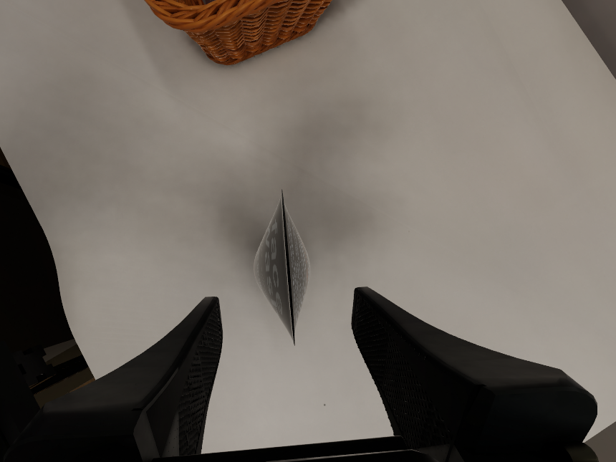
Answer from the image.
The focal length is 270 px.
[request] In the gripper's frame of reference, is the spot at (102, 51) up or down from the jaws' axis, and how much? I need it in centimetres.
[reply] Up: 15.0 centimeters
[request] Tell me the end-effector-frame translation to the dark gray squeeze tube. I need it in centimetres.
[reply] Left: 0.2 centimeters, up: 0.5 centimeters, forward: 3.2 centimeters
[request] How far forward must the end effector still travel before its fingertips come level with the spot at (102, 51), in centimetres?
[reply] About 23.9 centimeters
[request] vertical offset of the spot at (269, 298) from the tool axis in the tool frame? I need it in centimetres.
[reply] Down: 2.3 centimeters
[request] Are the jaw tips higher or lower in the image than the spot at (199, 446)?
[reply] Higher
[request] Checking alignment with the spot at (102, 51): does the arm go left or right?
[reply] Left
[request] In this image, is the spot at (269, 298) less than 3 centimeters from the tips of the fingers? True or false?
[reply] False
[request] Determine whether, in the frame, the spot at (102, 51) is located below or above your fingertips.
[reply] Above
